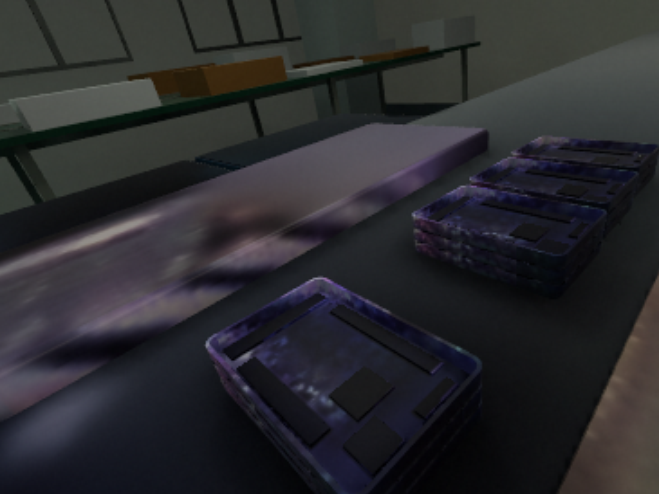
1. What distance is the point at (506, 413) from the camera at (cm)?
13.6
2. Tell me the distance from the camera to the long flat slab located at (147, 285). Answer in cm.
23.8
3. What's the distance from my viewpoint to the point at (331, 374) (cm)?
14.8
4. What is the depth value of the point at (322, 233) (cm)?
29.4
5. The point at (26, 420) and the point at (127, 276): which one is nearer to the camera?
point at (26, 420)
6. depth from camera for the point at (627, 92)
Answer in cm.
57.0
